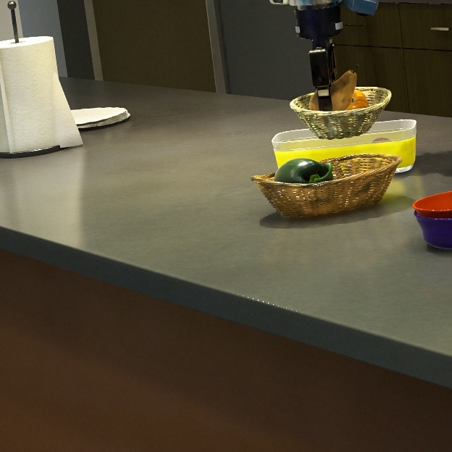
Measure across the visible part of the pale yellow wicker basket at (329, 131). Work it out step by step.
Physical size ~ 13.7 cm
Edges: (300, 119), (384, 108)
Size in pixels = sqrt((384 - 300)**2 + (119 - 108)**2) = 85 px
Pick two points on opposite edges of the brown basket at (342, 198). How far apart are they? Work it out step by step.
Physical size ~ 19.7 cm
Edges: (267, 198), (394, 173)
Size in pixels = sqrt((394 - 267)**2 + (198 - 173)**2) = 129 px
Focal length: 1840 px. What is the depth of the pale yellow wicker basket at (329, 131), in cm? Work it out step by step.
Distance = focal length * physical size / size in pixels = 1840 * 13.7 / 85 = 296.6 cm
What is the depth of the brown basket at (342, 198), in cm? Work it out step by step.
Distance = focal length * physical size / size in pixels = 1840 * 19.7 / 129 = 281.0 cm
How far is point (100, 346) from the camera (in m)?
3.484
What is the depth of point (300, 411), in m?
2.889
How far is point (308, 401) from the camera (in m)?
2.862
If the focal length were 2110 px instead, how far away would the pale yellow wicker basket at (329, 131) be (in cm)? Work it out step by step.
Distance = focal length * physical size / size in pixels = 2110 * 13.7 / 85 = 340.1 cm
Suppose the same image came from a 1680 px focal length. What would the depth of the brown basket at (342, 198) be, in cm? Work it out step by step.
Distance = focal length * physical size / size in pixels = 1680 * 19.7 / 129 = 256.6 cm
